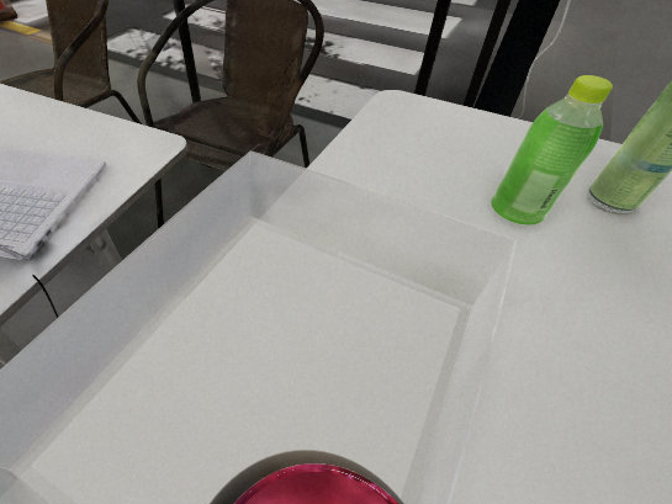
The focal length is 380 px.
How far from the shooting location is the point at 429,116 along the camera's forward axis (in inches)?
25.37

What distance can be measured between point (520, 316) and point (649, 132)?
24.4cm

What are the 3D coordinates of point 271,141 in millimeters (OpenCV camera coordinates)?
(-207, -320, 1105)

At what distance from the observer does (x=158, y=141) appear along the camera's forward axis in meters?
0.716

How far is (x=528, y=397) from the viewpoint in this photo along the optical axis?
330mm

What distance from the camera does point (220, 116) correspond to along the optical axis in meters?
1.338

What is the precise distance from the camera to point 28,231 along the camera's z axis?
1.659ft

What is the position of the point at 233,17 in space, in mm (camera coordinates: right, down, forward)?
(-382, -813, 1326)

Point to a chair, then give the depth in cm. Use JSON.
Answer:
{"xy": [245, 125], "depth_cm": 131.3}

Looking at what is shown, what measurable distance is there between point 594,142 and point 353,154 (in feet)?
0.883

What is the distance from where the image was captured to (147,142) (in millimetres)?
710

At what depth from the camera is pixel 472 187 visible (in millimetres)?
523

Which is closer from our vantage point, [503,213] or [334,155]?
[503,213]

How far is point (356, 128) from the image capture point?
60.1 centimetres

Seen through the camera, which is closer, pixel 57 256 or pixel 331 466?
pixel 331 466

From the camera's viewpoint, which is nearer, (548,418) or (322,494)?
(322,494)

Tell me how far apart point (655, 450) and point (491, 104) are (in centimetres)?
165.6

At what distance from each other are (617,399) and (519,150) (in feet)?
0.836
